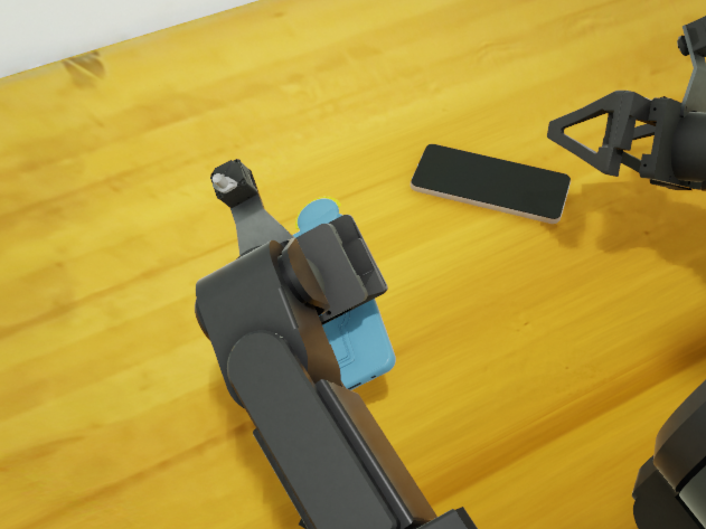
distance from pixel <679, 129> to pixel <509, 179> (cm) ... 26
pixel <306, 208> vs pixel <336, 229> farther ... pixel <306, 208>
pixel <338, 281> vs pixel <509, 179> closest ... pixel <338, 281>
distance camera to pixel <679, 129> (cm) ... 78
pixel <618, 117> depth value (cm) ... 76
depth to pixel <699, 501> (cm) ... 22
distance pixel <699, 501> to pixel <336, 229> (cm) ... 52
